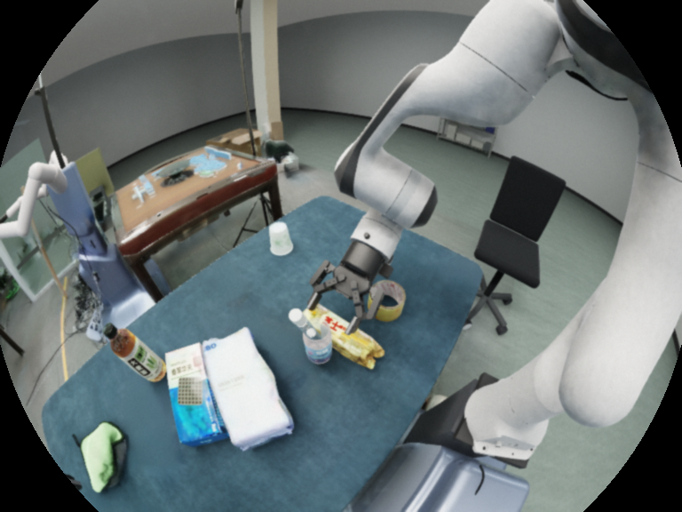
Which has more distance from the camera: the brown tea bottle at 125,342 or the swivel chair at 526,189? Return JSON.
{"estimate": "swivel chair"}
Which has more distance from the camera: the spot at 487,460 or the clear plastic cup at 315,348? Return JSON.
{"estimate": "spot at 487,460"}
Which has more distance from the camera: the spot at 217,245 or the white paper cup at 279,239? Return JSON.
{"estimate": "spot at 217,245"}
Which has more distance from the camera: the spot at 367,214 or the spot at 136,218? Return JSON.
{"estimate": "spot at 136,218"}
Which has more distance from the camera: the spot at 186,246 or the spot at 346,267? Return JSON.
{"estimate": "spot at 186,246"}
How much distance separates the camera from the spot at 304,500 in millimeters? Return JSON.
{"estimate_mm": 275}
